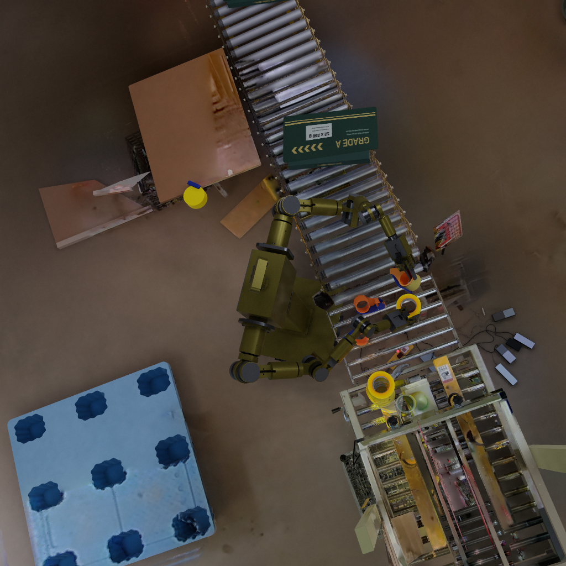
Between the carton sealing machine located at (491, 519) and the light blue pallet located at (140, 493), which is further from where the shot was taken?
The light blue pallet
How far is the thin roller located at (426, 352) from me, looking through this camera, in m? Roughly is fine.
3.2 metres
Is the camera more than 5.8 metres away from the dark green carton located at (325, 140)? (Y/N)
N
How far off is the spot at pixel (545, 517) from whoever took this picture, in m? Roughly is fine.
2.9 metres
